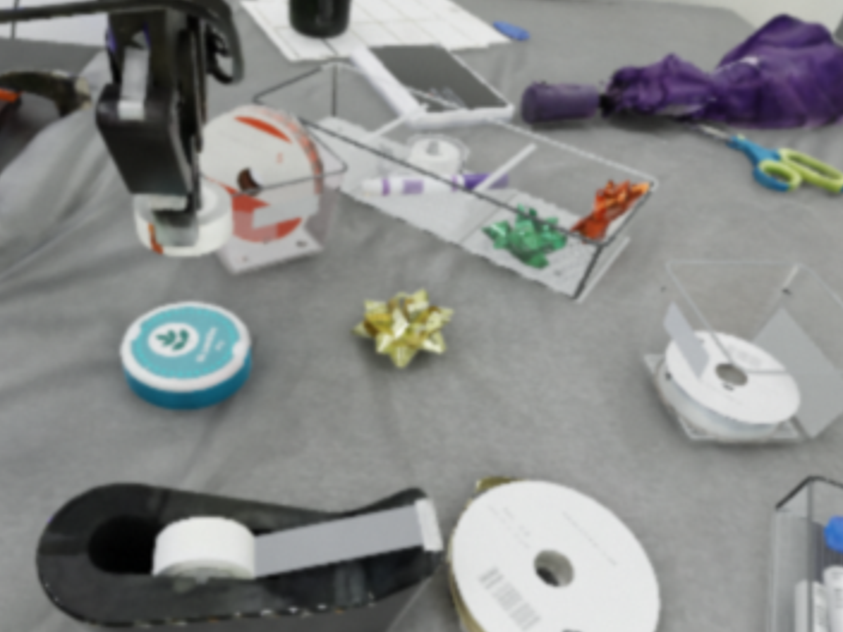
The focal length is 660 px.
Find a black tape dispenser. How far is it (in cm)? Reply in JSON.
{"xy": [137, 626], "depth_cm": 24.8}
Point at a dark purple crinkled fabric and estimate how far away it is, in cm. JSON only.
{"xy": [750, 77], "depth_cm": 73.8}
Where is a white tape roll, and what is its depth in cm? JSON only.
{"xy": [214, 211], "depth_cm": 36.1}
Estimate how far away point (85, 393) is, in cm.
40.1
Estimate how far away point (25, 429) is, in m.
0.378
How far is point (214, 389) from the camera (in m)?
0.393
